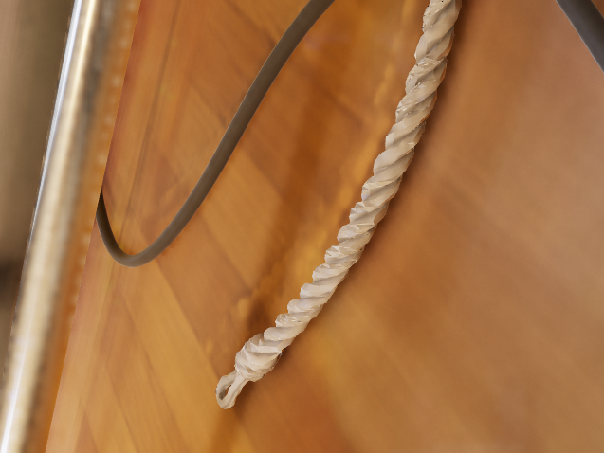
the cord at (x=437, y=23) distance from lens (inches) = 10.4
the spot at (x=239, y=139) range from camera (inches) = 15.8
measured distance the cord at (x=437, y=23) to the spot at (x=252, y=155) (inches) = 5.9
